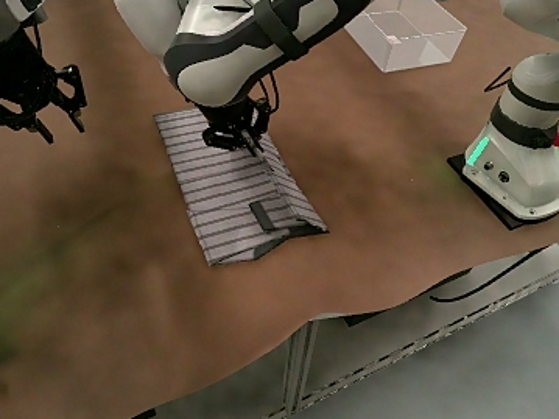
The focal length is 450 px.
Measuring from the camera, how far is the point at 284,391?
1.12 metres

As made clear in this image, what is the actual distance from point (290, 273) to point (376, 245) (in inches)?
6.51

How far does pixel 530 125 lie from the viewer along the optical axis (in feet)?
2.50

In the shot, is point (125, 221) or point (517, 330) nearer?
point (125, 221)

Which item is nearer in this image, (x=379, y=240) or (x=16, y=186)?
(x=379, y=240)

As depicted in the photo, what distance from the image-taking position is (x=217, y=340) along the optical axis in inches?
26.23

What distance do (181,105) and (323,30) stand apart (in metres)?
0.63

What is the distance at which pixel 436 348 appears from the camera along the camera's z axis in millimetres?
1424

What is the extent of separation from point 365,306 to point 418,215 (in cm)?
23.0

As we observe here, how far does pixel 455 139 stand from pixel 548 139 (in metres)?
0.24

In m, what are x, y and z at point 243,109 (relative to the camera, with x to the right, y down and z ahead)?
(-0.058, -0.164, 0.744)

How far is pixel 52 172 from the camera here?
0.87 m

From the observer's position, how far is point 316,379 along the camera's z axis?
1.24 m

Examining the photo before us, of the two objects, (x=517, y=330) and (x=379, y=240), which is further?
(x=517, y=330)

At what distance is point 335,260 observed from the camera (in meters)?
0.76

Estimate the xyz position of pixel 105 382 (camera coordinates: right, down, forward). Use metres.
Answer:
(-0.232, 0.233, 0.626)

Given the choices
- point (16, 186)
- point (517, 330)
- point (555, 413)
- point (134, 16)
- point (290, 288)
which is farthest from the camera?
point (517, 330)

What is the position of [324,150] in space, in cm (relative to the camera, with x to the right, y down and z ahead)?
(9.7, -12.6, 94.2)

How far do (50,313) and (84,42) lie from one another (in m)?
0.76

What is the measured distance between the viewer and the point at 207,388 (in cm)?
121.8

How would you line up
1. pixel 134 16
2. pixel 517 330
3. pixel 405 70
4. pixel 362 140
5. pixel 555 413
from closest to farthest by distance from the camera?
pixel 134 16, pixel 362 140, pixel 405 70, pixel 555 413, pixel 517 330

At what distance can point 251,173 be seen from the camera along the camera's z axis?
88.2 cm

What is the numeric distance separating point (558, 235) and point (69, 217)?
0.90 metres
